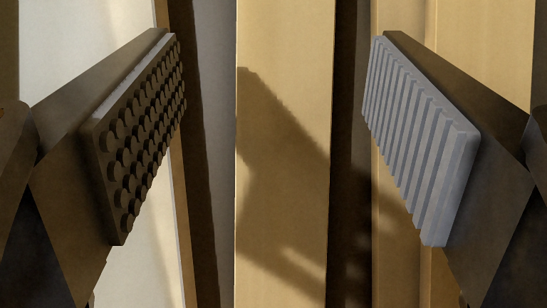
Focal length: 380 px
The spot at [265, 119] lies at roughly 5.2 in from the camera.
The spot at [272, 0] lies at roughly 5.0 in from the camera.
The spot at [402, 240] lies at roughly 5.8 in from the camera.
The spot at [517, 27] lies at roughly 5.1 in from the camera.
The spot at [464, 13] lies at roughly 5.0 in from the camera.
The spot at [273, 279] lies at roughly 5.4 in from the camera.
